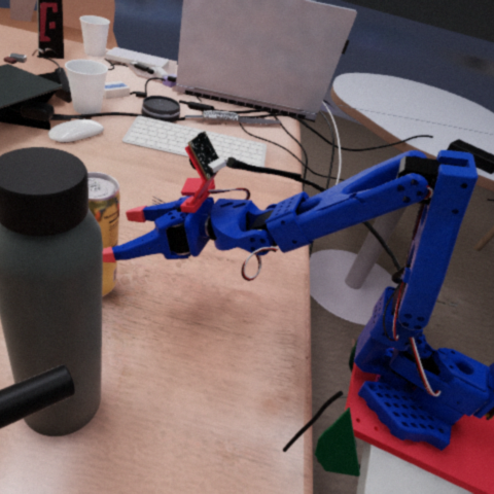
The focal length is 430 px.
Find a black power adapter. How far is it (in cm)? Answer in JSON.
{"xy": [33, 108], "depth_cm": 79.1}
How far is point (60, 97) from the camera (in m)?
0.912
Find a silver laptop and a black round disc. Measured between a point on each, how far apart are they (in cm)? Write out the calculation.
Silver laptop: pixel (298, 62), depth ≈ 94.6 cm
Black round disc: pixel (155, 107), depth ≈ 91.1 cm
Gap in the image plane ≈ 33.2 cm
Depth gap = 94.6 - 91.1 = 3.5 cm
Straight-line distance = √(gap in the image plane² + depth gap²) = √(33.2² + 3.5²) = 33.4 cm
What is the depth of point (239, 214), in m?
0.419
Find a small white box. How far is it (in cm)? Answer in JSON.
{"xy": [121, 87], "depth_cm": 96.5}
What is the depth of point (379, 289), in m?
1.736
